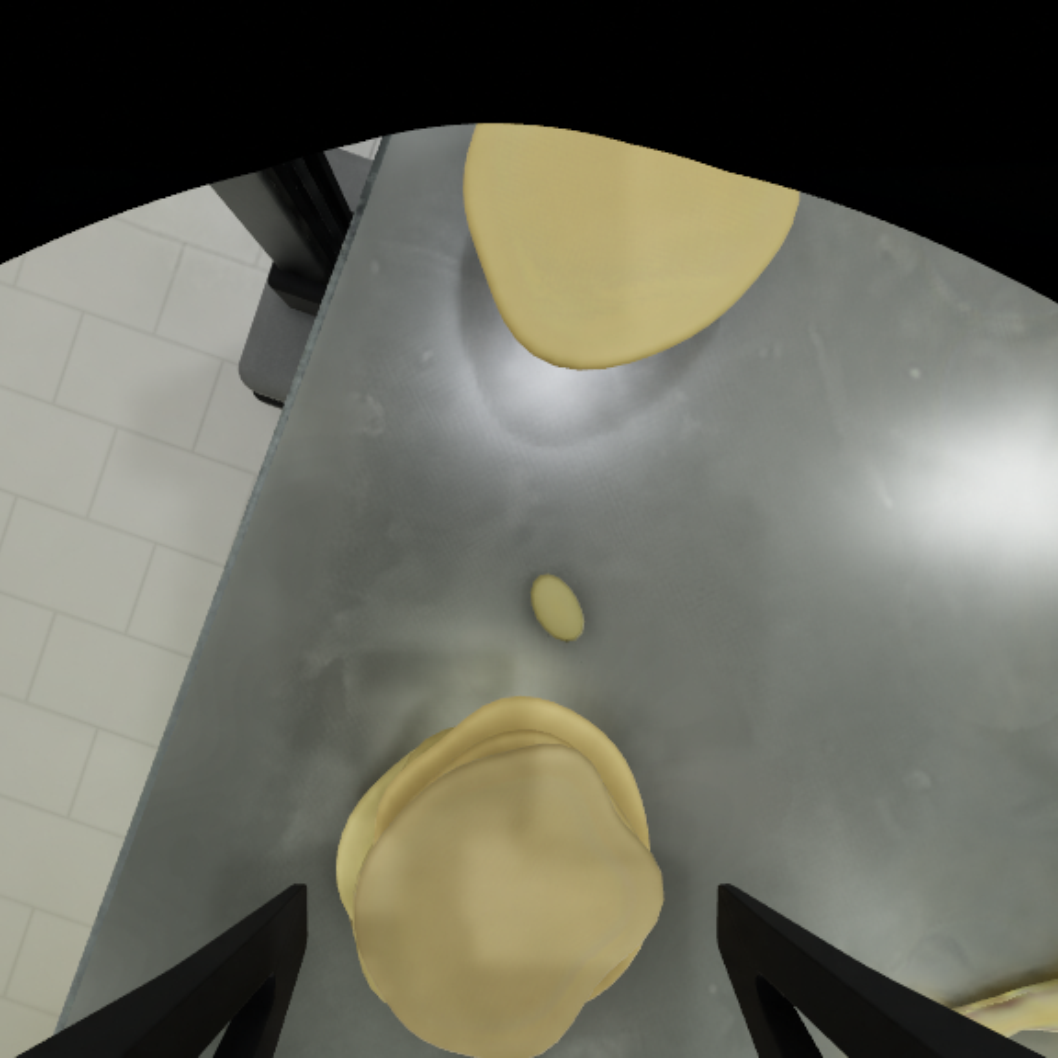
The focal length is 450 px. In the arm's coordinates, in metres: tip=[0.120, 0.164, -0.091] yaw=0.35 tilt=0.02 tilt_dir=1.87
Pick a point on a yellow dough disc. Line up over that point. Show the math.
Yellow dough disc: pixel (480, 961)
Going straight down, the gripper lands at: (511, 888)
Offset right in the image ≈ -0.007 m
Offset up in the image ≈ -0.018 m
Image right, in the arm's axes = (cos(yaw), sin(yaw)) = (cos(0.35), sin(0.35)) = (0.939, 0.343)
Image up, in the arm's axes = (-sin(yaw), cos(yaw)) = (-0.343, 0.939)
Move = offset right × image right + offset up × image up = -0.007 × (0.939, 0.343) + (-0.018) × (-0.343, 0.939) = (0.000, -0.019) m
New position = tip + move = (0.120, 0.164) + (0.000, -0.019) = (0.120, 0.145) m
Length of the move = √(0.000² + (-0.019)²) = 0.019 m
Lined up before moving (within 0.02 m)? 0.019 < 0.02, so yes
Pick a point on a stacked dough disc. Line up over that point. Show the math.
Stacked dough disc: pixel (625, 792)
Going straight down, the gripper lands at: (511, 888)
Offset right in the image ≈ 0.029 m
Offset up in the image ≈ 0.017 m
Image right, in the arm's axes = (cos(yaw), sin(yaw)) = (cos(0.35), sin(0.35)) = (0.939, 0.343)
Image up, in the arm's axes = (-sin(yaw), cos(yaw)) = (-0.343, 0.939)
Move = offset right × image right + offset up × image up = 0.029 × (0.939, 0.343) + 0.017 × (-0.343, 0.939) = (0.021, 0.026) m
New position = tip + move = (0.120, 0.164) + (0.021, 0.026) = (0.141, 0.190) m
Length of the move = √(0.021² + 0.026²) = 0.033 m
Lined up before moving (within 0.02 m)? 0.033 ≥ 0.02, so no
